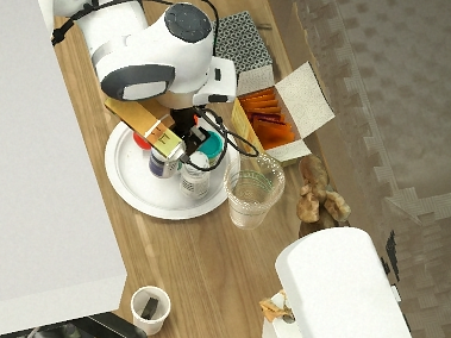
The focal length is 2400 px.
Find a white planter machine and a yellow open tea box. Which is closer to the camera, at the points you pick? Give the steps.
White planter machine: pixel (336, 292), depth ~ 347.1 cm
Yellow open tea box: pixel (306, 101), depth ~ 386.0 cm
Comparison: 347.1 < 386.0
Closer to the camera: white planter machine
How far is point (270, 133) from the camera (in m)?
3.884
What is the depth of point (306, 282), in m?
3.481
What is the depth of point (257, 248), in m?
3.848
